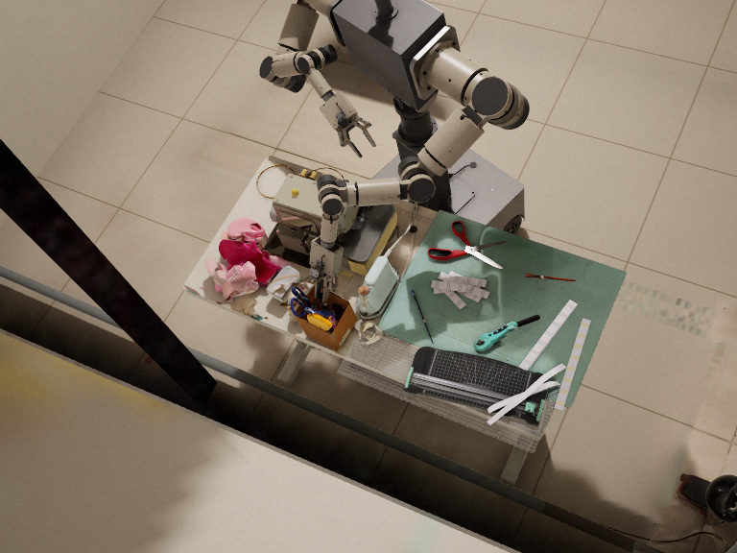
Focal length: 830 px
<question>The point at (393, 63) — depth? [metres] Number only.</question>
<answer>2.38</answer>
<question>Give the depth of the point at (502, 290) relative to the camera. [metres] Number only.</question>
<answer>2.44</answer>
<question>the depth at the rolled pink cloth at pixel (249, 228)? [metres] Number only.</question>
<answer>2.60</answer>
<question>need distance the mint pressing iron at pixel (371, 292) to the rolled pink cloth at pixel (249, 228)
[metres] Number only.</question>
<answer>0.48</answer>
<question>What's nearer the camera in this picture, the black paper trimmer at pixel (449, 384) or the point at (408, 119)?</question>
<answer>black paper trimmer at pixel (449, 384)</answer>
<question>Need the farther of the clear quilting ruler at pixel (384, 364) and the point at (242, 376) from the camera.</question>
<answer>point at (242, 376)</answer>
